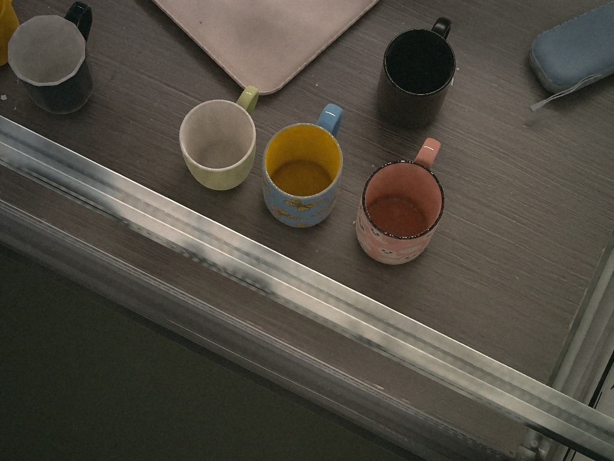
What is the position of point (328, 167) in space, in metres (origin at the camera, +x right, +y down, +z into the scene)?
(0.024, -0.072, 1.312)

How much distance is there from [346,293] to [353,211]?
1.483 feet

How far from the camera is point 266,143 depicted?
4.415ft

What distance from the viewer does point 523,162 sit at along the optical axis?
1.347m

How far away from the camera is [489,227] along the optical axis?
4.340 feet

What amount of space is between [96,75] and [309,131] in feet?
0.959

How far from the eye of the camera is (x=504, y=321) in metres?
1.291

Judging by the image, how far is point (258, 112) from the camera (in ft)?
4.449

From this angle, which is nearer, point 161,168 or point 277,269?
point 277,269

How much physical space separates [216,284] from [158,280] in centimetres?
6.7

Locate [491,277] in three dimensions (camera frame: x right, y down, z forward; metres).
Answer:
(0.210, 0.054, 1.306)

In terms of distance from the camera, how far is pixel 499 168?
4.410 ft

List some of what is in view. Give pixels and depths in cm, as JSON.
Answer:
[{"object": "blue mug", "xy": [294, 169], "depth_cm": 132.8}, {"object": "pink mug", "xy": [408, 202], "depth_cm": 131.7}, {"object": "light blue pencil case", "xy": [557, 64], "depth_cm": 133.8}, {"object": "black mug", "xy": [410, 74], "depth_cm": 136.6}, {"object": "dark green mug", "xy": [59, 54], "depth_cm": 133.9}, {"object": "light green mug", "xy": [232, 143], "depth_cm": 133.0}]

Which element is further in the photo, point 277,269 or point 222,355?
point 222,355

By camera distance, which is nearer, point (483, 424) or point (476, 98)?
point (483, 424)

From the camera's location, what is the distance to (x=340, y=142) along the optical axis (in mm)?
1348

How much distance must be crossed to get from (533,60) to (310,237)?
0.342 metres

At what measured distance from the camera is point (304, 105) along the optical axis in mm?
1360
